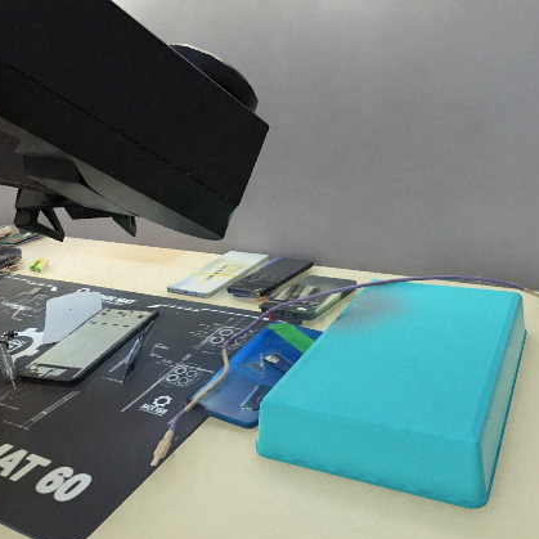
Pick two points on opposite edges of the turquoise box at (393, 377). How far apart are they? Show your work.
Real span ≈ 17.6 cm
Edge pixels: (301, 356), (510, 404)
Apparent span = √((510 - 301)² + (404 - 356)²) = 214 px
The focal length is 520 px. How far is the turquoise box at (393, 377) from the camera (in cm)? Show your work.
Depth = focal length · real span / apparent span = 520 · 17.6 / 214 = 42.8 cm
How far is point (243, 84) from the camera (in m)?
0.356
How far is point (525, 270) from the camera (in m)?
0.640
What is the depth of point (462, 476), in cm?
34.5
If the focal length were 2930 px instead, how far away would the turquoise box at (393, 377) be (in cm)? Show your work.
Depth = focal length · real span / apparent span = 2930 · 17.6 / 214 = 241.0 cm
